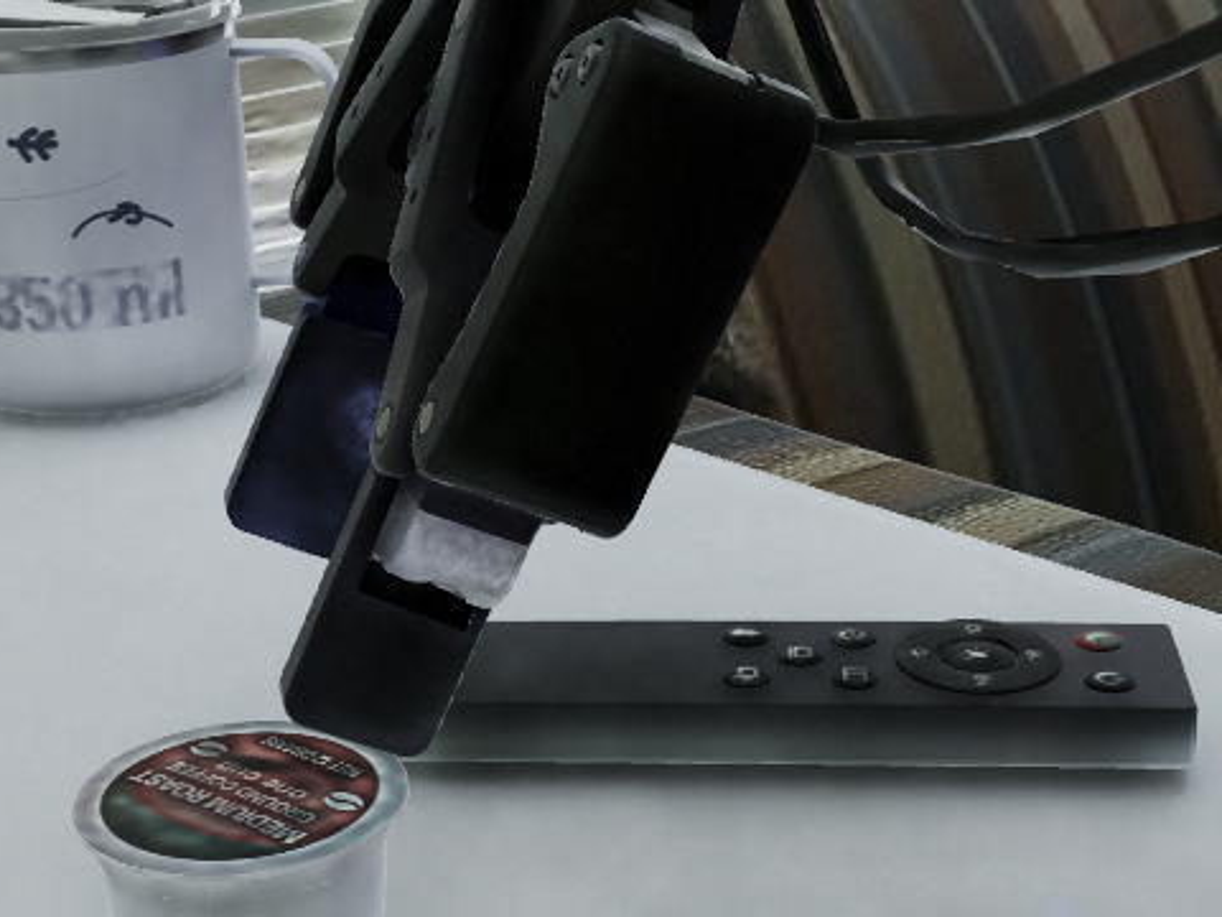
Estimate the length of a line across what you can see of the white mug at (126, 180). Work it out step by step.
True span: about 9.8 cm
Endpoints: (118, 43), (141, 410)
Span in the image = sqrt((141 - 118)^2 + (410 - 43)^2) = 368 px
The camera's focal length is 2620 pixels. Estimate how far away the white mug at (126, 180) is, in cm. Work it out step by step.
Depth = focal length * true span / span in the image = 2620 * 9.8 / 368 = 69.8 cm
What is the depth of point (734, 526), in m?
0.605
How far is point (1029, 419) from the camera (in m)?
0.931
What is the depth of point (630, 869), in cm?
45.5
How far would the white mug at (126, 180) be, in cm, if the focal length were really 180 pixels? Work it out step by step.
Depth = focal length * true span / span in the image = 180 * 9.8 / 368 = 4.8 cm
